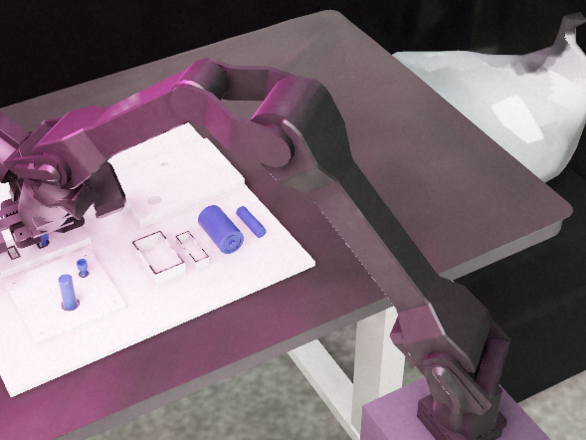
The camera depth at point [21, 358] is 41.9 in.
Relative to the camera, the large blue cylinder at [228, 239] sits at a depth of 46.1 in.
Measured from the camera, point [52, 296] is 44.2 in away.
The depth of point [442, 230] is 48.4 in.
The camera sees point [218, 98] at a depth of 33.3 in.
The distance between the camera and point [302, 22] comes out to 63.2 in.
As the crow flies, the large blue cylinder at [228, 239] to point [64, 382] is 10.2 in.
